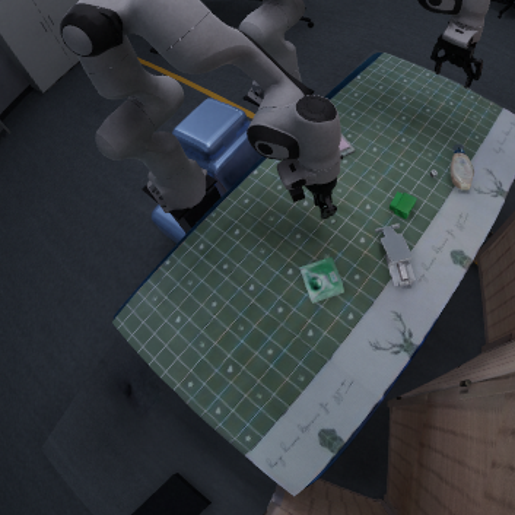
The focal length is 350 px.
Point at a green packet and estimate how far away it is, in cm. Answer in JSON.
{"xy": [323, 282], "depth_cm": 87.9}
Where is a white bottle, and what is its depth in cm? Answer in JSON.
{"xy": [464, 167], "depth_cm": 92.8}
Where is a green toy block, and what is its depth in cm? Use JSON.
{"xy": [399, 204], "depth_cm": 91.7}
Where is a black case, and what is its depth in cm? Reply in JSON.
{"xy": [177, 512], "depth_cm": 124.8}
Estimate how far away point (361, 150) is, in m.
1.04
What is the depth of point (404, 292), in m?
0.85
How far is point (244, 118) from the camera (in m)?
1.15
